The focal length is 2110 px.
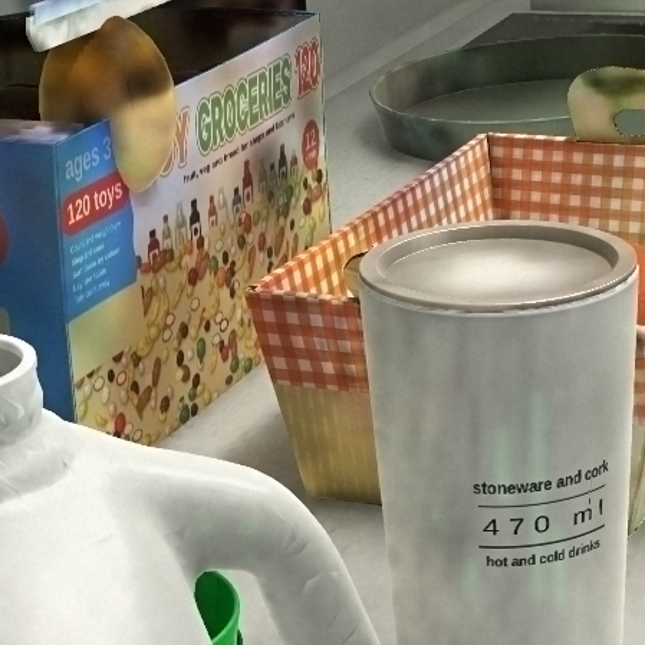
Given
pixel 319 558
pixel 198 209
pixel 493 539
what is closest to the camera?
pixel 319 558

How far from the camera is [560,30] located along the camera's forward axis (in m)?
1.761

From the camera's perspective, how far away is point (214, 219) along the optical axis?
996mm

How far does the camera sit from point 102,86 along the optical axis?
895 millimetres

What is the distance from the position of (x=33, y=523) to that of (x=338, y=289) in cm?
58.9

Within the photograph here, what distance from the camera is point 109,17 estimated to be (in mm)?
906

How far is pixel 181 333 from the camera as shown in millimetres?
976

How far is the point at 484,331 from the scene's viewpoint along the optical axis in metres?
0.626

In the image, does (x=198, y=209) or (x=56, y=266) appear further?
(x=198, y=209)

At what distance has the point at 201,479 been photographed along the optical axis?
1.202 feet

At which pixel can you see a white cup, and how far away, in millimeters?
(532, 619), 662 millimeters

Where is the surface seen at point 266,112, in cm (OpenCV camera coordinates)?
(-2.8, -10.3, 103.9)

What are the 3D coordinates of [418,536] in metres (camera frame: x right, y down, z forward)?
(0.030, 0.067, 0.665)

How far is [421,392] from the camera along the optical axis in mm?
643

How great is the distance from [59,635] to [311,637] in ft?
0.220

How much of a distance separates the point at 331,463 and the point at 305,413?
2.5cm

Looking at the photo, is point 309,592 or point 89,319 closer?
point 309,592
